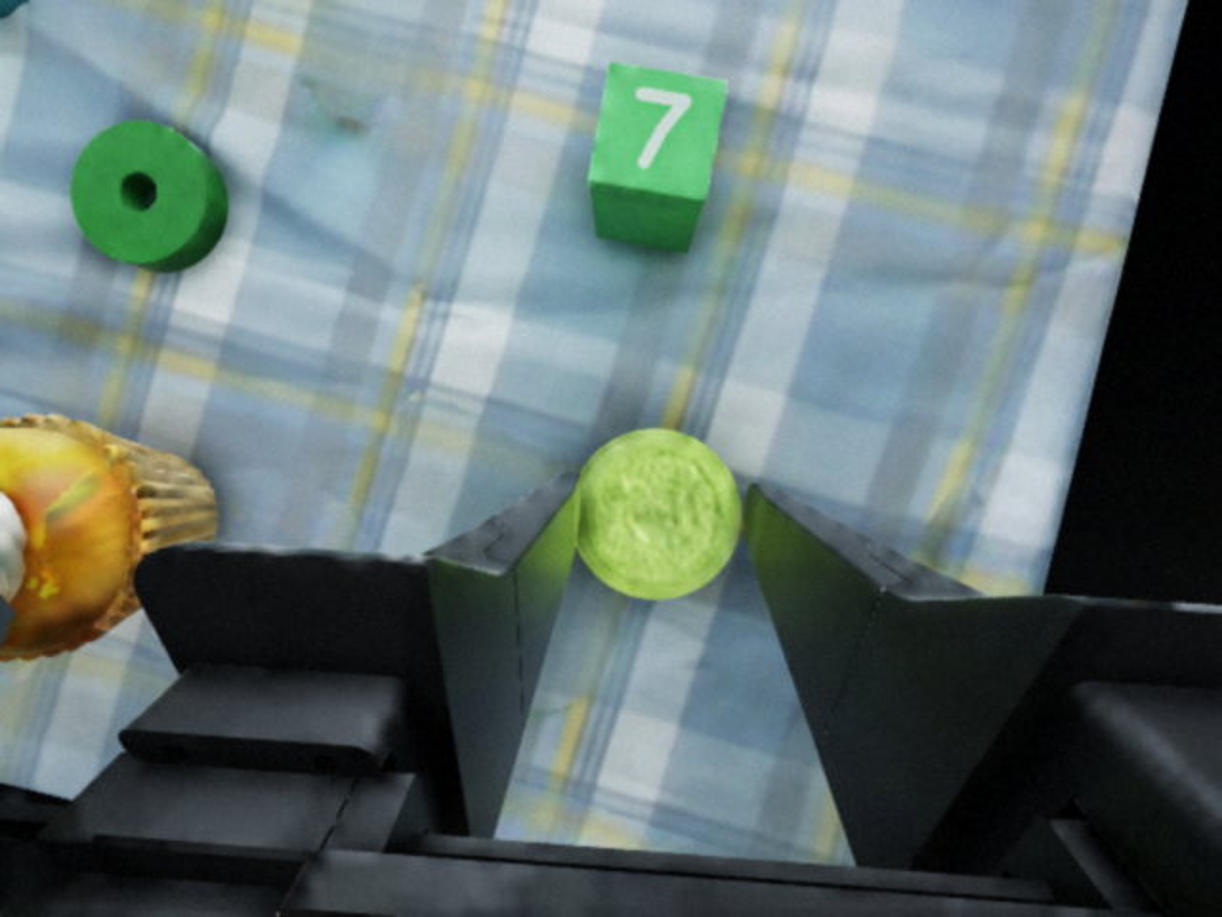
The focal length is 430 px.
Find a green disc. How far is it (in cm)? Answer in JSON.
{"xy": [195, 232], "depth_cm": 13.4}
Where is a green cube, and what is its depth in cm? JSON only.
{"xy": [636, 132], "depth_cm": 10.7}
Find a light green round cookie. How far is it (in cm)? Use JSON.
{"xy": [674, 497], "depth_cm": 11.2}
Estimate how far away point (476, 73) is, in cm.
13.8
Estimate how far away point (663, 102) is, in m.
0.11
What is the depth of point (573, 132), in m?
0.14
